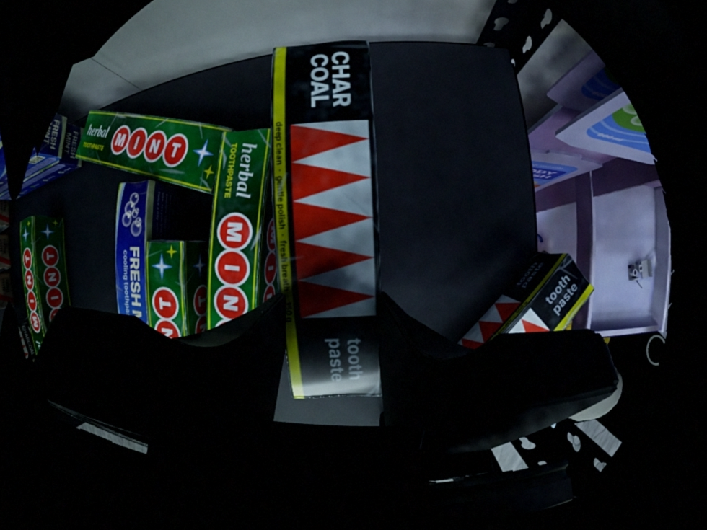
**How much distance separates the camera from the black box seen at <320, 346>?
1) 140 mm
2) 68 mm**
1

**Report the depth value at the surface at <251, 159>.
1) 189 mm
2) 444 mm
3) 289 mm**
1

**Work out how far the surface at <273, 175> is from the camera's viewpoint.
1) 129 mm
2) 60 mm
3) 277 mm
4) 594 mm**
1

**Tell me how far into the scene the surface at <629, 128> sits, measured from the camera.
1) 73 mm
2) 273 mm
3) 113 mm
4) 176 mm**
4

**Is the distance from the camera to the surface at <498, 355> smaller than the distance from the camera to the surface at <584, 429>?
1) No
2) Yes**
2

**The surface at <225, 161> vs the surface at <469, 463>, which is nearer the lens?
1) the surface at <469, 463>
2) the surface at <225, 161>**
1

